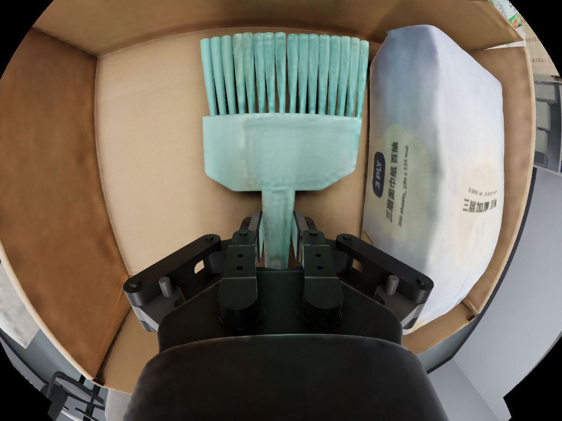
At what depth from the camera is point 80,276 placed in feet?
0.35

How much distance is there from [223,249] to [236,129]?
7.7 cm

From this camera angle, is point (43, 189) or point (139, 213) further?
point (139, 213)

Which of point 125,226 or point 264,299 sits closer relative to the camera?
point 264,299

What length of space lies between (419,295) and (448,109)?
8.8 centimetres

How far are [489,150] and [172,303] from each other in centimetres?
18.8

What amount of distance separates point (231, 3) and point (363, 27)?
0.10m

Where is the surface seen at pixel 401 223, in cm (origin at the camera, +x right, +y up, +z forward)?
(7.8, -0.9, 12.3)

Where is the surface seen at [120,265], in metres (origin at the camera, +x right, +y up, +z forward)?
(-0.158, -0.054, 0.164)

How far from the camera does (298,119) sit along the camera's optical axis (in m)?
0.13

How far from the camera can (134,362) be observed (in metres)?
0.11

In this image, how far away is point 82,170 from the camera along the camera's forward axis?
4.57 inches

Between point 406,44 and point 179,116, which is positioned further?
point 179,116

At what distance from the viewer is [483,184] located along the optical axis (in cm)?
8.6

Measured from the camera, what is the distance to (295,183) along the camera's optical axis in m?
0.14

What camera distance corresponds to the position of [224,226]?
17.6cm

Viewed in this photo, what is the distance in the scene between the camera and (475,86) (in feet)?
0.25
